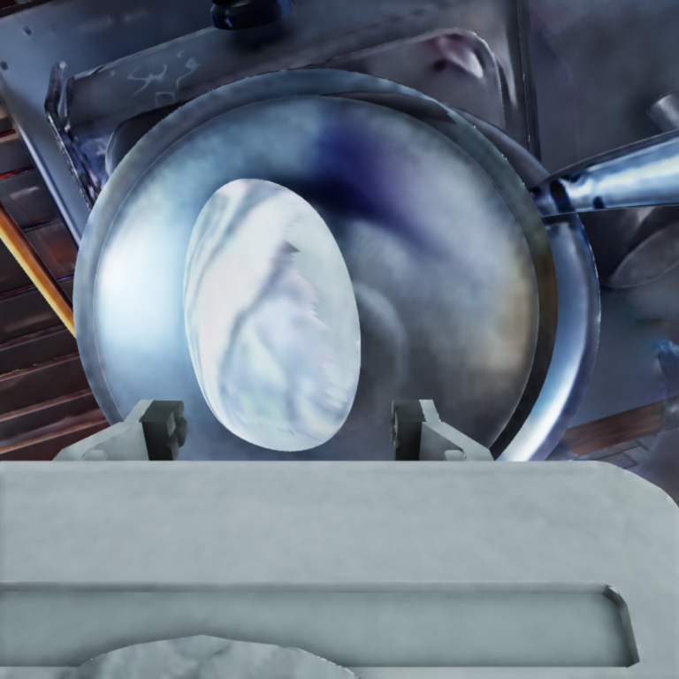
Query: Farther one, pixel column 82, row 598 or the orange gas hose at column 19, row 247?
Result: The orange gas hose at column 19, row 247.
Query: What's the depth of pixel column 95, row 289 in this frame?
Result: About 23.9 centimeters.
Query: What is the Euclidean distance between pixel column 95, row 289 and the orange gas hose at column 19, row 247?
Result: About 19.4 centimeters.
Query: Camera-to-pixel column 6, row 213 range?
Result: About 36.6 centimeters.
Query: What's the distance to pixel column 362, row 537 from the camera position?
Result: About 9.9 centimeters.
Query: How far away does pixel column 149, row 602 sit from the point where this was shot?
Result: About 8.8 centimeters.
